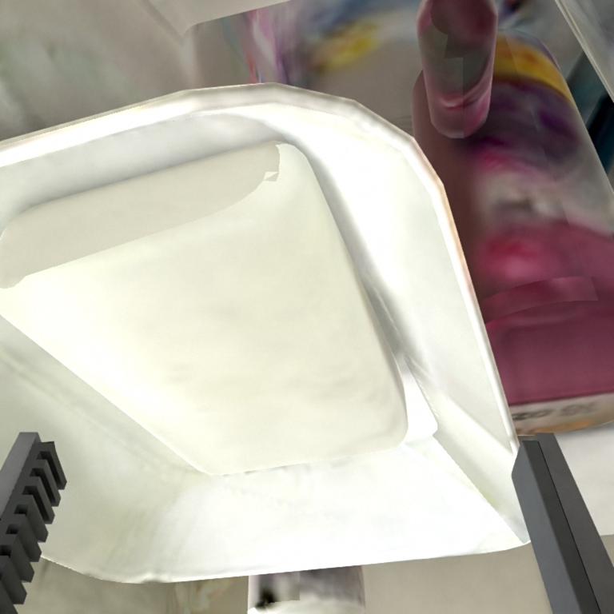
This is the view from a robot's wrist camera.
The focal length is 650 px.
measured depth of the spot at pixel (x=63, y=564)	10 inches
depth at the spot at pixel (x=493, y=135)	10 inches
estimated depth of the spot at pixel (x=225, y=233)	5 inches
